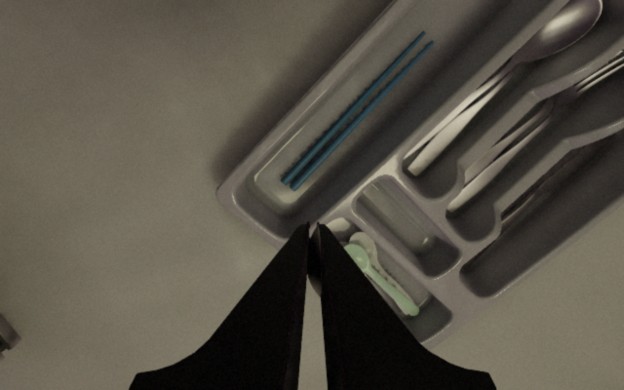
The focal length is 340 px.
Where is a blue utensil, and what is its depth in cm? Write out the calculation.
Location: (309, 169)
Edge pixels: (291, 189), (433, 41)
Apparent size = sqrt((433 - 291)^2 + (189 - 41)^2) = 205 px
Physical size ≈ 18.1 cm
Depth = focal length * physical size / apparent size = 340 * 18.1 / 205 = 30.0 cm
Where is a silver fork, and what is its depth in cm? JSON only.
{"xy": [565, 96], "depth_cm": 33.3}
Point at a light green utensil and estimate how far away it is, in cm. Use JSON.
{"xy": [361, 256], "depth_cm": 35.1}
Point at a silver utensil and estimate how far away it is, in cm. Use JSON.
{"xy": [417, 164], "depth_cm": 33.8}
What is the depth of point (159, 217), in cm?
32.5
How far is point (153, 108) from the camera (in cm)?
29.3
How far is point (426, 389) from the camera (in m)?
0.069
